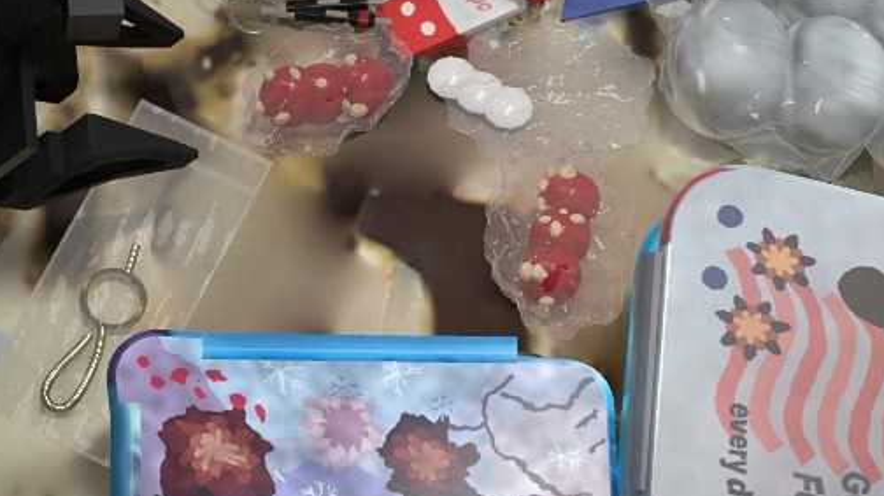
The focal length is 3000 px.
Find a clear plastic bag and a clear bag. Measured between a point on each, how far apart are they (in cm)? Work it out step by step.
Clear plastic bag: at (306, 85), depth ≈ 137.2 cm
Clear bag: at (551, 65), depth ≈ 141.6 cm
Difference across the image ≈ 11.1 cm
Depth difference = 141.6 - 137.2 = 4.4 cm
Total distance = √(difference across the image² + depth difference²) = √(11.1² + 4.4²) = 11.9 cm
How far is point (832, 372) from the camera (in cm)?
126.7
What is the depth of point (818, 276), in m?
1.282
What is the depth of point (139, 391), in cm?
124.9
